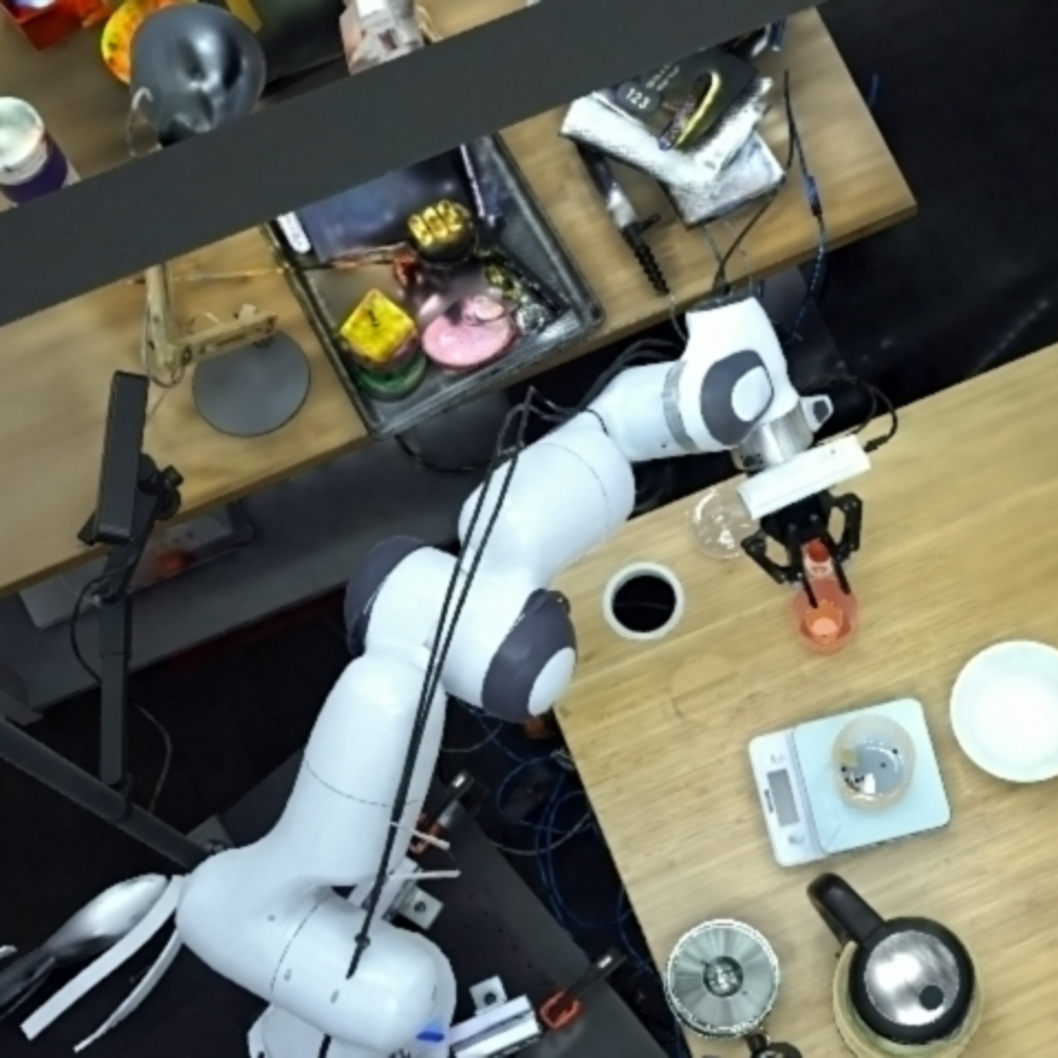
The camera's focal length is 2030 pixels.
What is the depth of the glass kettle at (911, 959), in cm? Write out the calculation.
Actual size ≈ 13.7 cm
Edge pixels: (835, 976), (971, 947)
Size in the image = √((971 - 835)² + (976 - 947)²) = 139 px
Depth = focal length × actual size / size in the image = 2030 × 13.7 / 139 = 200.1 cm
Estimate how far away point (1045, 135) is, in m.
3.336
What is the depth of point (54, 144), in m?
2.553
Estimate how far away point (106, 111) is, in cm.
268.6
